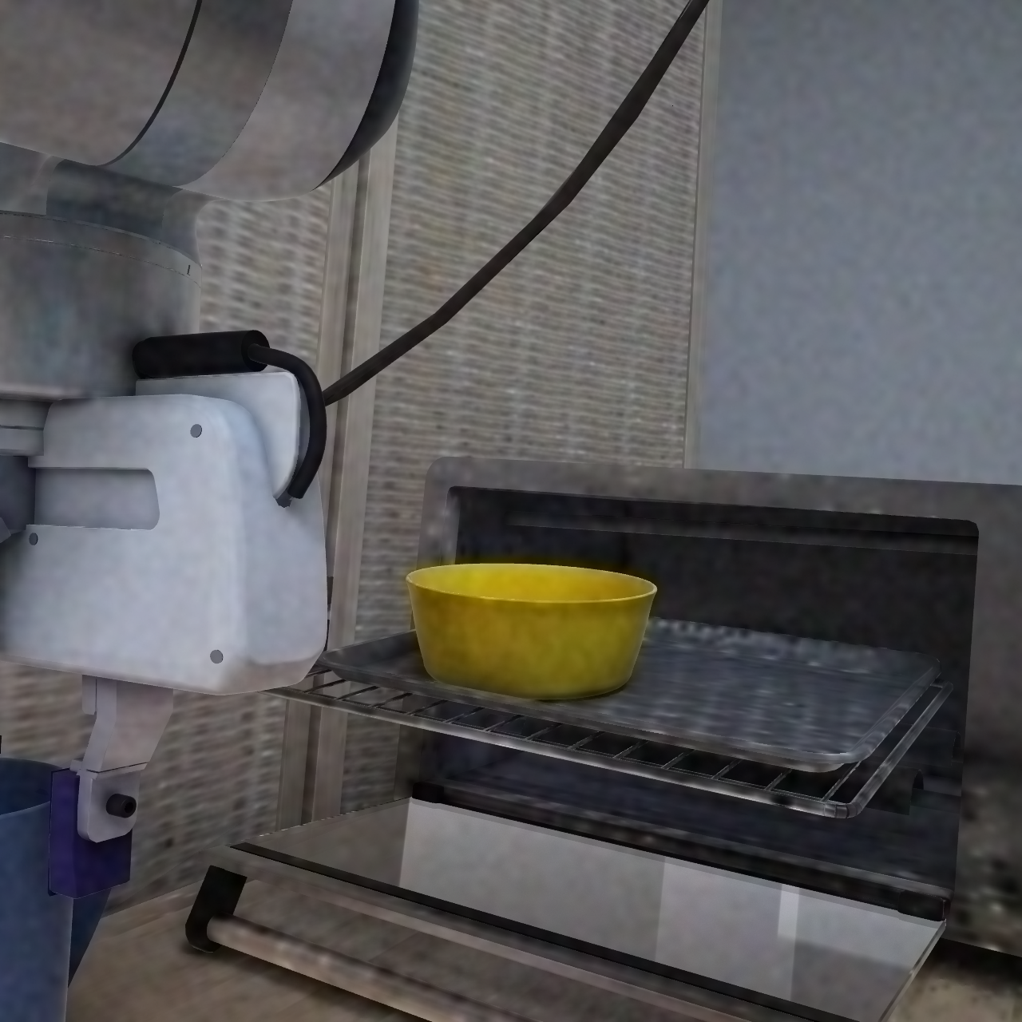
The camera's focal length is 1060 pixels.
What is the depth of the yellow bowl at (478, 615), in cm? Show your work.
Actual span ≈ 10.5 cm
Edges: (416, 631), (644, 631)
Apparent span = 644 - 416 = 228 px
Depth = focal length * actual span / apparent span = 1060 * 10.5 / 228 = 48.8 cm
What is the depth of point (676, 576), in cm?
82.4
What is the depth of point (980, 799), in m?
0.467
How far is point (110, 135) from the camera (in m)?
0.230
